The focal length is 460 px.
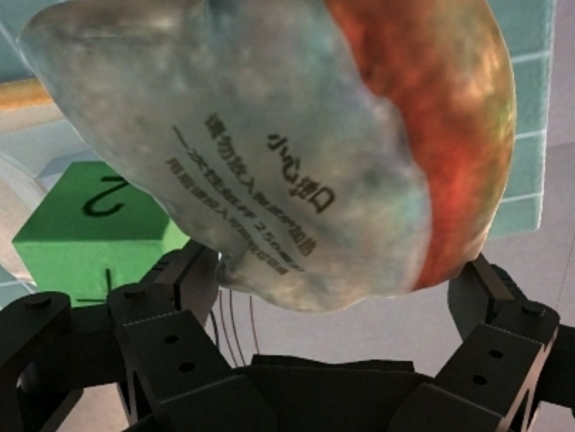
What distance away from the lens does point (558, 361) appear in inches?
3.80

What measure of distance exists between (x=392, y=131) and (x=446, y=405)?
2.21 inches

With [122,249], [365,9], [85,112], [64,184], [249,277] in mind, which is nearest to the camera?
[365,9]

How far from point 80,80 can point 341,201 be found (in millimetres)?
61

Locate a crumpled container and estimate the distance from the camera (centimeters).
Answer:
(237, 121), 10.1 centimeters

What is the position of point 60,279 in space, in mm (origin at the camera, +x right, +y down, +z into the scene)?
(-106, 30, 234)

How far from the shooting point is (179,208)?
0.122 m

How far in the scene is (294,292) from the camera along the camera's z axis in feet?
0.458

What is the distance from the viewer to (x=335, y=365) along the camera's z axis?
0.087 metres

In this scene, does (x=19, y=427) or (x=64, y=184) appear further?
(x=64, y=184)

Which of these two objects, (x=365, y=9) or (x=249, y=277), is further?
(x=249, y=277)

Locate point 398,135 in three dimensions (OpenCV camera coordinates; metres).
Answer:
(0.024, -0.017, 0.097)

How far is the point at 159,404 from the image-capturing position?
0.068m

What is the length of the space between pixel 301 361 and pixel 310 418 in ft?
0.053

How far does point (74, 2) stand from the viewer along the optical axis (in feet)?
0.336

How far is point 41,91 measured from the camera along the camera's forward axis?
265 mm

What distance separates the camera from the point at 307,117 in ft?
0.318

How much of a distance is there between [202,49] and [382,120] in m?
0.039
